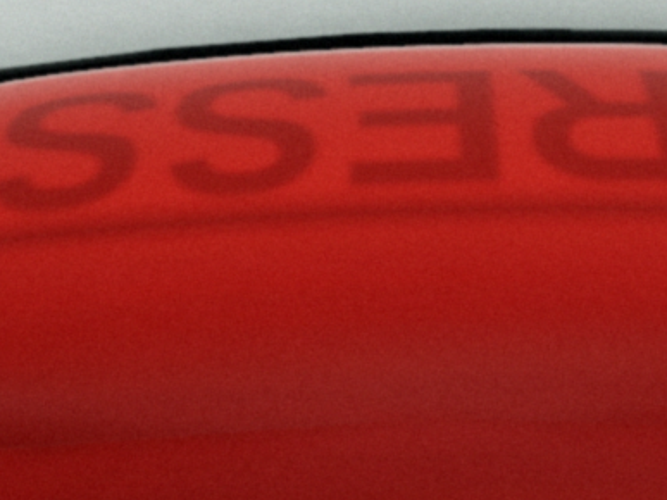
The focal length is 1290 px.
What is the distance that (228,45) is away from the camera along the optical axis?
64 mm

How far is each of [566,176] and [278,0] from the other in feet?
0.10

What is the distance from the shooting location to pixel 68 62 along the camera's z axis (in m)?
0.07

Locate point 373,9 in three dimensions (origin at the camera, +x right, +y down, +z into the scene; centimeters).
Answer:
(0.2, -1.3, 7.0)

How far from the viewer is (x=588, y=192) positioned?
0.04m

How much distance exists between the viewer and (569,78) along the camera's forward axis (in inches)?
1.97

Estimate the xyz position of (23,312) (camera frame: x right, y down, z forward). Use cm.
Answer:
(-1.1, 0.2, 4.5)

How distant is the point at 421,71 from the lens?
51 millimetres

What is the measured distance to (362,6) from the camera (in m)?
0.07

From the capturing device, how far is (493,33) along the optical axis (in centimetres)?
6.3

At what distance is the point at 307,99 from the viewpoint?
5.0 cm

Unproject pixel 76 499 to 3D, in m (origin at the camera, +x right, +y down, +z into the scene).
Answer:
(-0.009, 0.008, 0.044)

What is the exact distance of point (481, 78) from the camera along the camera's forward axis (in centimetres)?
5.0

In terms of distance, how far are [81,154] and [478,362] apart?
17 millimetres
